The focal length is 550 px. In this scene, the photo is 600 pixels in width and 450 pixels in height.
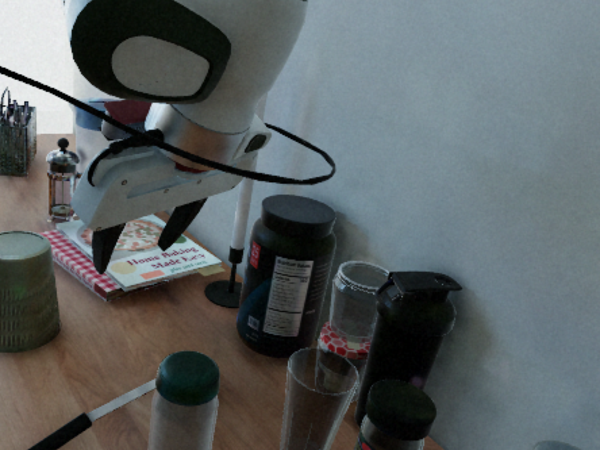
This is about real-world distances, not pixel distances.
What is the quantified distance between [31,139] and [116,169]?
112.8cm

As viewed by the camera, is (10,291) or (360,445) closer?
(360,445)

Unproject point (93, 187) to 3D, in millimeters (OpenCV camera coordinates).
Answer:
(-177, -32, 462)

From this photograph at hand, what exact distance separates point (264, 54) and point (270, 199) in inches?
16.76

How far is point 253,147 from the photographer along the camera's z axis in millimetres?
553

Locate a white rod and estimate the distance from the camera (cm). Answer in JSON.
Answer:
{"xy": [241, 235], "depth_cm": 96.0}

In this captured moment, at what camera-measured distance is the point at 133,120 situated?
510 mm

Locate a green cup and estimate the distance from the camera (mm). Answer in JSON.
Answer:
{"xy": [3, 306], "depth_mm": 729}

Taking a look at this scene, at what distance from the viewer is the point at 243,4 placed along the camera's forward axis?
394 millimetres

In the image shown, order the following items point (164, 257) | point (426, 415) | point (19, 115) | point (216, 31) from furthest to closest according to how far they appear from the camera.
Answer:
point (19, 115) > point (164, 257) > point (426, 415) > point (216, 31)

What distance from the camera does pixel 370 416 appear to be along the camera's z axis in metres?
0.56

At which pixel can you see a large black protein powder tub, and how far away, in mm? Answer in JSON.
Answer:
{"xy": [264, 314], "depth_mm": 825}

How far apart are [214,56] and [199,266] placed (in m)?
0.67

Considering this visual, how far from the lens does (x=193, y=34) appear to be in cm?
38.0

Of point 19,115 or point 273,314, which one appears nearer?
point 273,314

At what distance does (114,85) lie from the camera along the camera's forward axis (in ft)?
1.26

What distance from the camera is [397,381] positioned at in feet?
1.97

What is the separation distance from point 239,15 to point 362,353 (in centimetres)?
49.8

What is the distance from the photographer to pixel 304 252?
0.78 meters

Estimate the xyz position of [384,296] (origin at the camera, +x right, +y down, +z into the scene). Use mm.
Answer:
(102, 88, 689)
